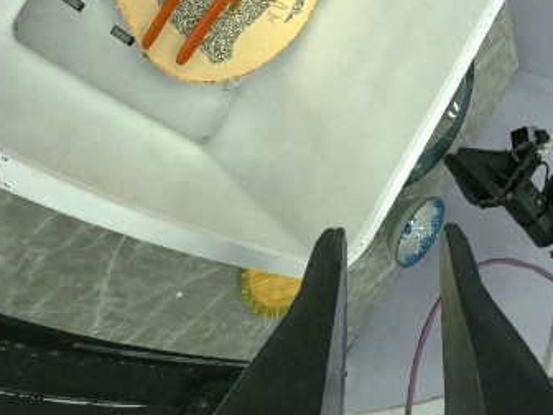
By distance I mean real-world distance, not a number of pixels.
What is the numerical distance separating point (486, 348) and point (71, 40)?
11.70 inches

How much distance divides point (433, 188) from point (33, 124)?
665mm

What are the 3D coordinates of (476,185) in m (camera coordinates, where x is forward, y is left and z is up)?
(0.549, -0.274, 0.027)

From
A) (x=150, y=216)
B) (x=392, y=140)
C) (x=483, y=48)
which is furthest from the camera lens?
(x=483, y=48)

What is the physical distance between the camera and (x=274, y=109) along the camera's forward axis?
1.137 ft

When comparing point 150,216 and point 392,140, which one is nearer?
point 150,216

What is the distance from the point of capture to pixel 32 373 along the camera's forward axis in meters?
0.361

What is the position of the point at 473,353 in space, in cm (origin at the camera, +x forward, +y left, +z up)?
(8.4, -4.1, -3.3)

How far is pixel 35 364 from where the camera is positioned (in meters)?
0.361

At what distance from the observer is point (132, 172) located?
0.675 ft

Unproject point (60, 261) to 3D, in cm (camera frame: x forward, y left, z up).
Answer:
(34.1, 18.7, -4.9)

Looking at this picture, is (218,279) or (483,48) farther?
(483,48)

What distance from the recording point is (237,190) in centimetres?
31.6

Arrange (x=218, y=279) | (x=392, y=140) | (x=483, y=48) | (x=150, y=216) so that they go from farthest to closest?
1. (x=483, y=48)
2. (x=218, y=279)
3. (x=392, y=140)
4. (x=150, y=216)

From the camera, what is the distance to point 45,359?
0.366 metres

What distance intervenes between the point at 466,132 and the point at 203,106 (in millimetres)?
533

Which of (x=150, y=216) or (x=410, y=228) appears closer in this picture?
(x=150, y=216)

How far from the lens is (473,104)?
67.8 cm

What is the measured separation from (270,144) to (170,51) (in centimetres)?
10.8

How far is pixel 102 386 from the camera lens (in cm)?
42.6

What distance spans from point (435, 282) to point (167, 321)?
1.790ft

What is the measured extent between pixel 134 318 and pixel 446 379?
1.206 ft

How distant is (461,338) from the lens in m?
0.094
